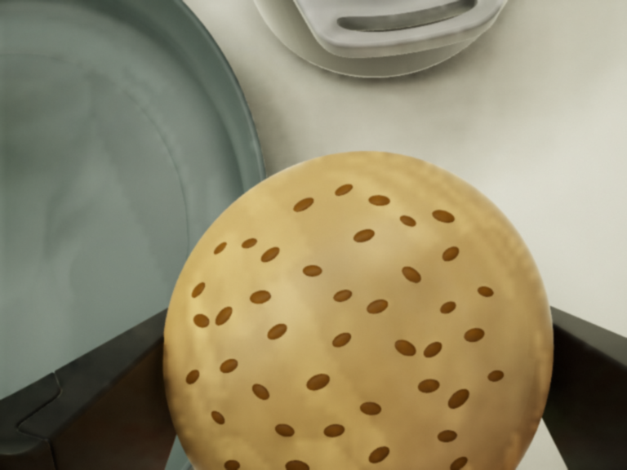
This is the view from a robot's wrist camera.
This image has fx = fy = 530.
> How far away does the spot at x=146, y=142 sit from the point where this was shot?
[1] 0.39 metres
[2] 0.22 metres
2
> What's the depth of the spot at x=15, y=211 in this frame?
[1] 0.44 metres
[2] 0.22 metres
2
> Does the gap between the lens and the spot at x=578, y=99 exceed 0.3 metres?
[1] No
[2] Yes
1
> How far is the spot at x=382, y=410 from me, looking through this camera?
[1] 0.07 metres
[2] 0.12 metres
1
> Quick one: depth of the spot at x=335, y=126?
[1] 0.21 metres
[2] 0.37 metres
1
> Camera-to-spot at x=562, y=101 range?
[1] 0.13 metres
[2] 0.08 metres
[3] 0.20 metres
3
> If I drew a straight line from the spot at x=382, y=410 to the spot at x=578, y=99, how long would it be?
[1] 0.18 metres
[2] 0.10 metres
[3] 0.30 metres
[4] 0.06 metres
1
